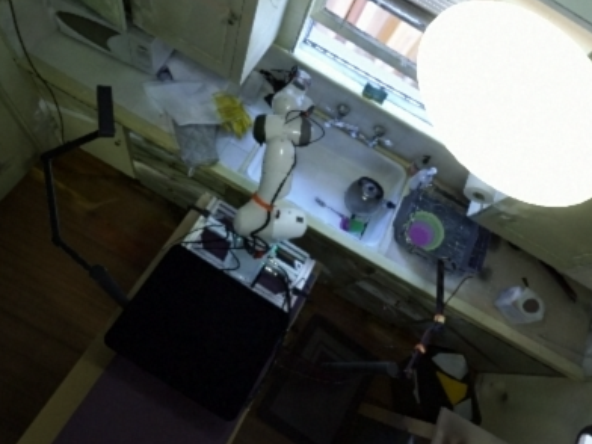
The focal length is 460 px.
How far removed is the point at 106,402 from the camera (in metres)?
1.753

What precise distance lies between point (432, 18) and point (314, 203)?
3.667 ft

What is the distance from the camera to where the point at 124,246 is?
2.789m

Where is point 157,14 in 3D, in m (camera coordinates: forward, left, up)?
(1.636, 0.519, 0.785)

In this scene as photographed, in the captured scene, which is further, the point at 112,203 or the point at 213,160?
the point at 112,203

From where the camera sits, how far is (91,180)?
2.833 meters

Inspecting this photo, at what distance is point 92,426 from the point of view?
1729mm

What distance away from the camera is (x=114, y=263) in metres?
2.758

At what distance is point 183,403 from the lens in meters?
1.805

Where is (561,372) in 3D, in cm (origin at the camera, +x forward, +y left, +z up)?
(221.9, -124.9, -67.9)

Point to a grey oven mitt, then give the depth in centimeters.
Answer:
(191,151), 200.9 centimeters

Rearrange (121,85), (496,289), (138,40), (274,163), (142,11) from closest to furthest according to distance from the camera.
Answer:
1. (274,163)
2. (142,11)
3. (138,40)
4. (121,85)
5. (496,289)

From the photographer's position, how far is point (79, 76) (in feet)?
6.630

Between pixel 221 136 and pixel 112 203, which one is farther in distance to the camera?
pixel 112 203

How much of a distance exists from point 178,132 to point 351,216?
92.9cm

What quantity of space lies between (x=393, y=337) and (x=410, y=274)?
3.284 ft

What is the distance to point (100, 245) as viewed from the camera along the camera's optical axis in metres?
2.764

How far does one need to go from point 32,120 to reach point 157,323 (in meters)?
1.383
